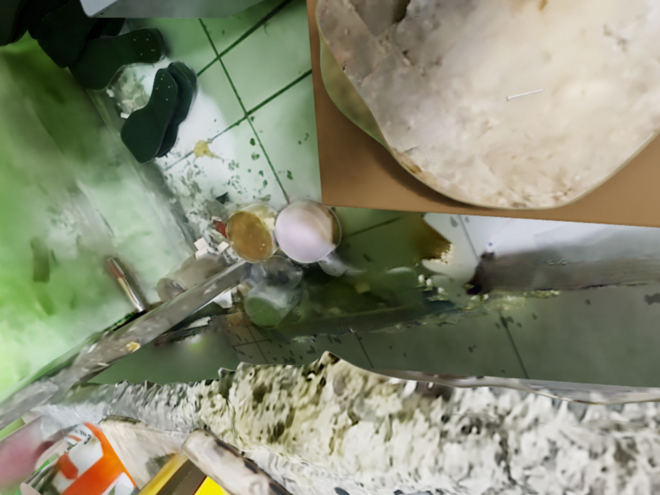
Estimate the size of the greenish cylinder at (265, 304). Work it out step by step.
Physical size ≈ 10.8 cm
Edge pixels: (252, 320), (284, 284)
Apparent size = √((284 − 252)² + (320 − 284)²) = 48 px
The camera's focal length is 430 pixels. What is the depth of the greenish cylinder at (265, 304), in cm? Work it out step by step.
Depth = focal length × physical size / apparent size = 430 × 10.8 / 48 = 96.8 cm
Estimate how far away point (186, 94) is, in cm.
85.5
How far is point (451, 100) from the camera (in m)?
0.25
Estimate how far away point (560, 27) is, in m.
0.22
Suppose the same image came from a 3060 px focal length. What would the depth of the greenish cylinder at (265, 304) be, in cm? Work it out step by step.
Depth = focal length × physical size / apparent size = 3060 × 10.8 / 48 = 688.5 cm
